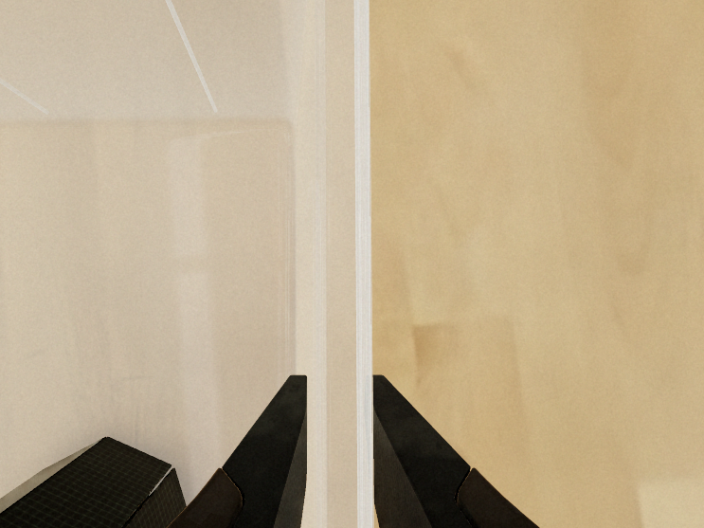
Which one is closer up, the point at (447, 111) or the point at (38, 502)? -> point at (38, 502)
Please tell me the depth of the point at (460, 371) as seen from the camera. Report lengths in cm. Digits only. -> 24.9
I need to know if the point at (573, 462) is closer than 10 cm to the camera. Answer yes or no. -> No
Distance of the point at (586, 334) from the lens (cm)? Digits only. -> 25.3
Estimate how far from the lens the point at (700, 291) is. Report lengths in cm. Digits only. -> 25.7
